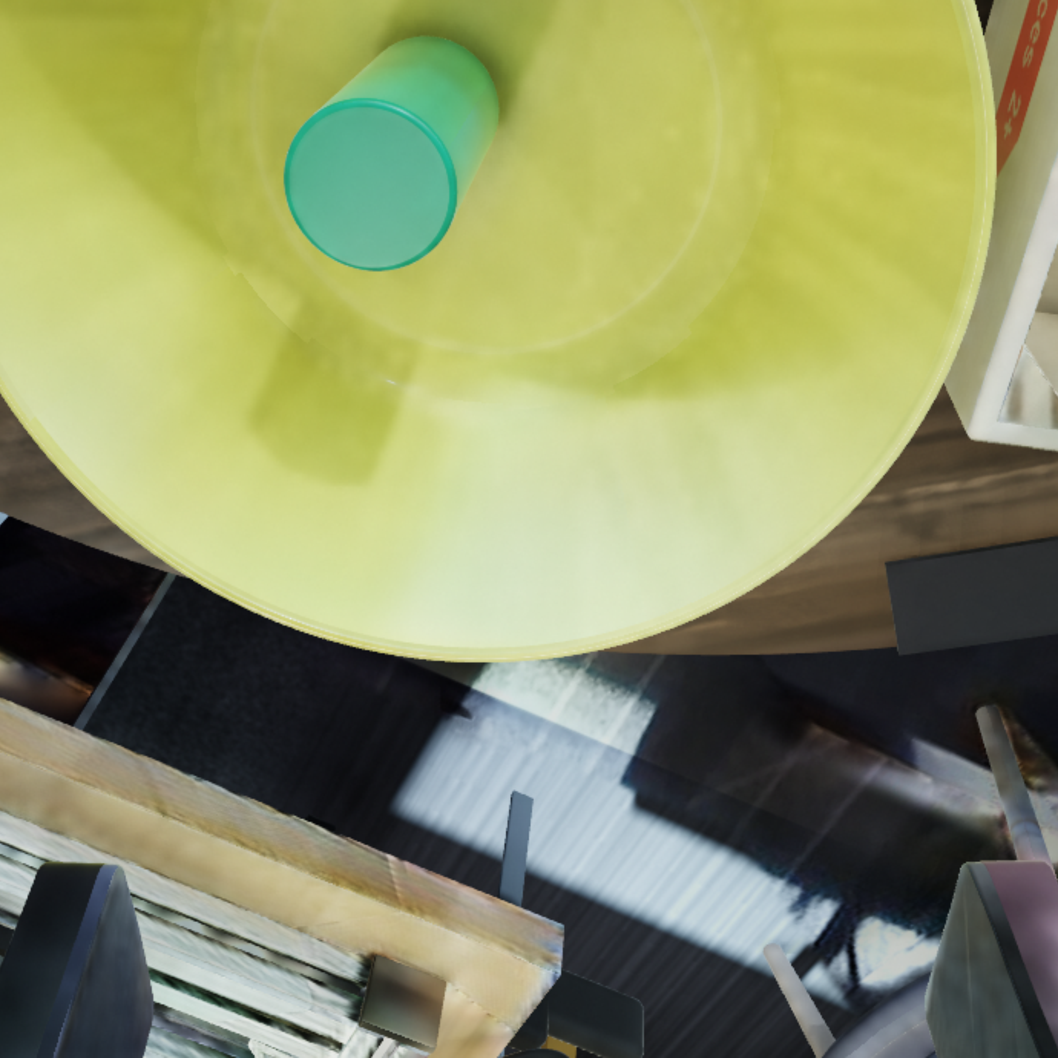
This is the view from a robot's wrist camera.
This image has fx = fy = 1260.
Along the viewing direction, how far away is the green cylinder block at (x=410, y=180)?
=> approximately 8.0 inches
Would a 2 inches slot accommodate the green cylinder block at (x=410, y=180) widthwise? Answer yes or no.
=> yes
